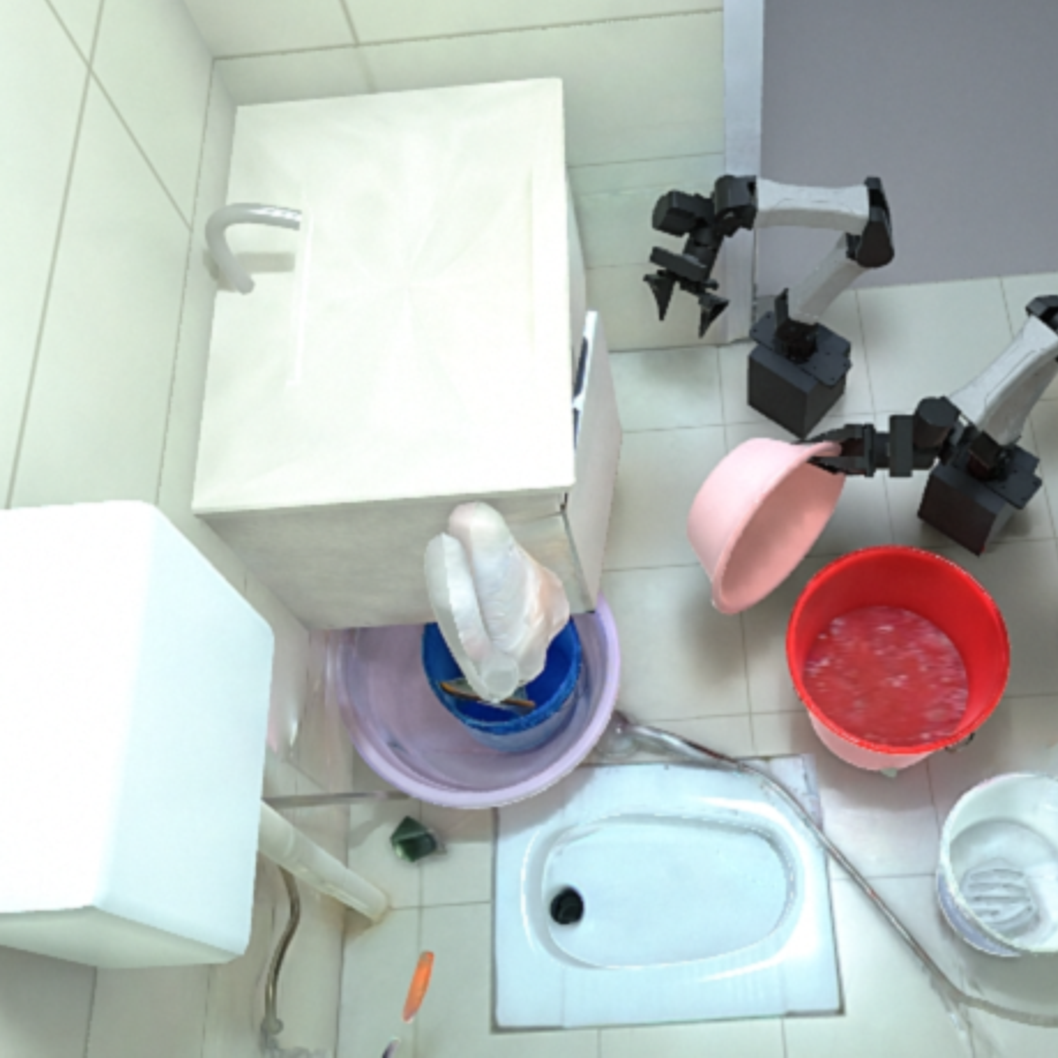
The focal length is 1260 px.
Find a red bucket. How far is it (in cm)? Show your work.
Location: (913, 648)
Edge pixels: (793, 685), (1004, 620)
Size in the image = √((1004 − 793)² + (685 − 620)²) = 221 px
True size ≈ 35.3 cm
Depth = focal length × true size / size in the image = 1260 × 35.3 / 221 = 201.3 cm
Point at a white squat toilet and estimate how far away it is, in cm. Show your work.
Location: (747, 883)
Edge pixels: (491, 901), (829, 883)
Size in the image = √((829 − 491)² + (901 − 883)²) = 338 px
True size ≈ 58.4 cm
Depth = focal length × true size / size in the image = 1260 × 58.4 / 338 = 217.7 cm
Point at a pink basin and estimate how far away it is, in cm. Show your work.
Location: (731, 522)
Edge pixels: (710, 577), (807, 447)
Size in the image = √((807 − 710)² + (577 − 447)²) = 162 px
True size ≈ 24.0 cm
Depth = focal length × true size / size in the image = 1260 × 24.0 / 162 = 186.7 cm
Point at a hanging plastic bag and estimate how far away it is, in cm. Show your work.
Location: (508, 600)
Edge pixels: (444, 638), (532, 560)
Size in the image = √((532 − 444)² + (638 − 560)²) = 118 px
True size ≈ 16.4 cm
Depth = focal length × true size / size in the image = 1260 × 16.4 / 118 = 175.1 cm
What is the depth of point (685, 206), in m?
2.008
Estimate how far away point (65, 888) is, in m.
1.017
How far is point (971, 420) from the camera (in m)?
1.912
